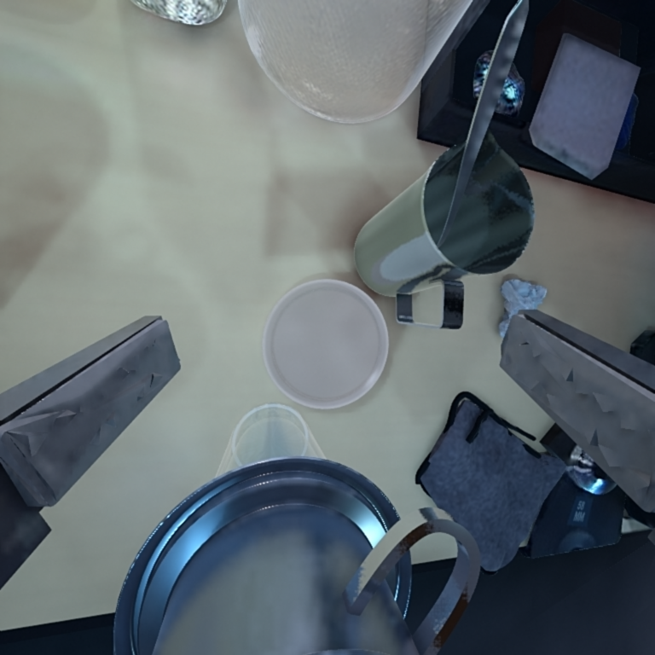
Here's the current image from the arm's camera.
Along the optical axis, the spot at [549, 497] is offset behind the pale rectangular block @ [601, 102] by 2.2 inches.
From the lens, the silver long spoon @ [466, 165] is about 5.1 inches away.
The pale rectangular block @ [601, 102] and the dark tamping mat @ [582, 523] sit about 15.1 inches from each other.
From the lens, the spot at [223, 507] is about 3.3 inches away.
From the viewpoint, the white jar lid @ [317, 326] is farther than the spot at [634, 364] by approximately 6.2 inches.
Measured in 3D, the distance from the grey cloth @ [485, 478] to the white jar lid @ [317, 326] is 8.2 inches.
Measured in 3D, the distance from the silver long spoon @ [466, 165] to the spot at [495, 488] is 10.5 inches.
